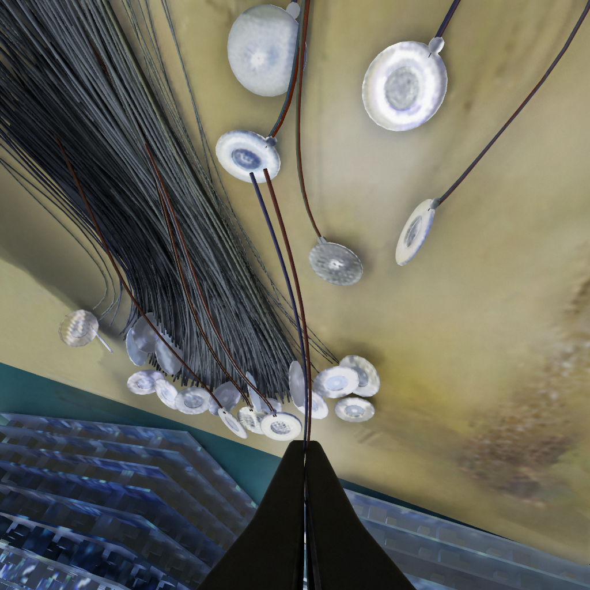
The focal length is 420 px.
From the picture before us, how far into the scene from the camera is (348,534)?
6.4cm

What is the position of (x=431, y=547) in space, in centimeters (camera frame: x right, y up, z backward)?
(7.2, -13.3, -22.3)

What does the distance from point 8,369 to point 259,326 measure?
8.31 inches

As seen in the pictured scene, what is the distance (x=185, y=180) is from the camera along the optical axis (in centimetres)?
10.9

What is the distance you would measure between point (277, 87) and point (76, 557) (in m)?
0.227

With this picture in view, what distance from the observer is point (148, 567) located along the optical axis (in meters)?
0.199

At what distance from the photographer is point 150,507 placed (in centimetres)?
23.5

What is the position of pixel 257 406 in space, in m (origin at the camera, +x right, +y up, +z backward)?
(-0.014, -0.041, -0.158)

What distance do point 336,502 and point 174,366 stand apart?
0.105m

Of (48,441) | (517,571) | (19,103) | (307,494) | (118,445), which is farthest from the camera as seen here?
(48,441)

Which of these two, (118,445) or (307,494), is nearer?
(307,494)

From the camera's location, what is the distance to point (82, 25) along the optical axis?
0.091 metres

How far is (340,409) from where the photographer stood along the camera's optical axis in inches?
6.53

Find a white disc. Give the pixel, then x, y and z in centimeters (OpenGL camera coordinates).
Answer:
(309, 411), at (0.3, -2.4, -8.6)

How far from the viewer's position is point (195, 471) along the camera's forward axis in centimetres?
24.9

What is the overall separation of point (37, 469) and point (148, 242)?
0.202 metres

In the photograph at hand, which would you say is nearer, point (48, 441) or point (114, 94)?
point (114, 94)

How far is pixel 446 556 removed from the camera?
218 millimetres
